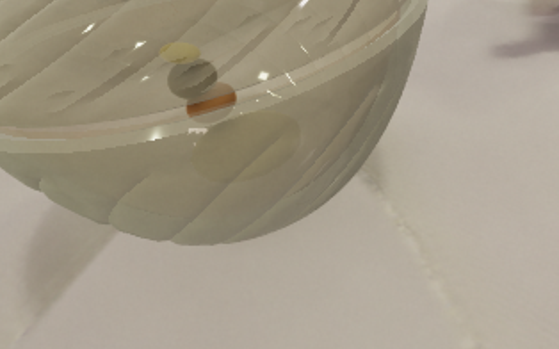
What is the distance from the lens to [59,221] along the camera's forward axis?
14.8 cm

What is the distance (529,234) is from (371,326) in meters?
0.049

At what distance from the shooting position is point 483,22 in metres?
0.198

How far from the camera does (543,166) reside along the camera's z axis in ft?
0.359

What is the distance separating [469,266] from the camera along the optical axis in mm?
93

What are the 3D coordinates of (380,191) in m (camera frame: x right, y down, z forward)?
(0.034, 0.005, 0.119)

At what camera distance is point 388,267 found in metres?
0.099

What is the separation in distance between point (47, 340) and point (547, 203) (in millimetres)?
139

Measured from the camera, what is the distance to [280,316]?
0.321 feet

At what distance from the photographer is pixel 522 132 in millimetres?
123

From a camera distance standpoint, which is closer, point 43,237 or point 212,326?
point 212,326

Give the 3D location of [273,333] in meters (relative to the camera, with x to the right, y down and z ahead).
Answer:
(0.000, 0.036, 0.095)

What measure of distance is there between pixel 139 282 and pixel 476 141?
0.117 metres

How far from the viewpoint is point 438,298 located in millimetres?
90

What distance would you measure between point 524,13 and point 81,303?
0.252 m
